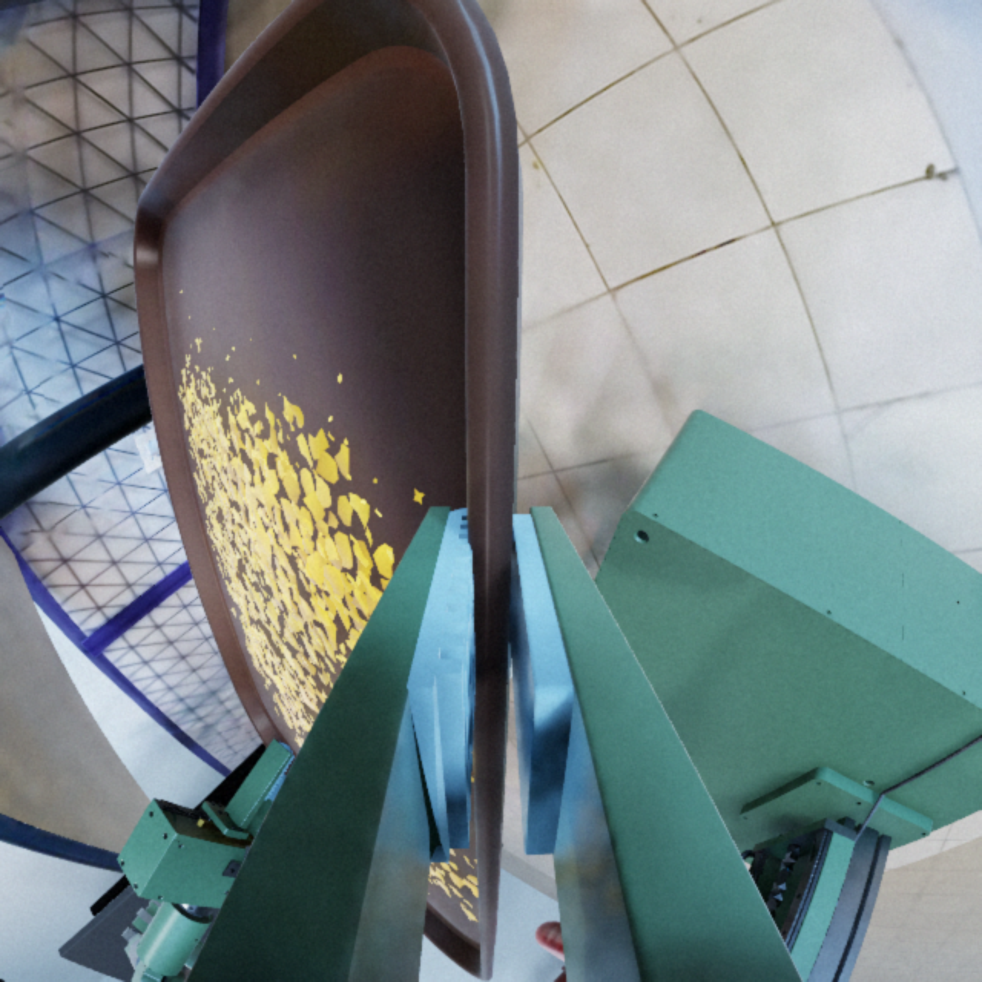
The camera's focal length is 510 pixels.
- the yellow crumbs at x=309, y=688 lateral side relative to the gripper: left
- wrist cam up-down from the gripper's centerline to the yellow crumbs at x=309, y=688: down by 0.096 metres
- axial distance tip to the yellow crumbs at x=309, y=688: 0.091 metres
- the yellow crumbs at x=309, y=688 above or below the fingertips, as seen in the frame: below
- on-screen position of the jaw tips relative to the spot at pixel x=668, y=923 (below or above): above
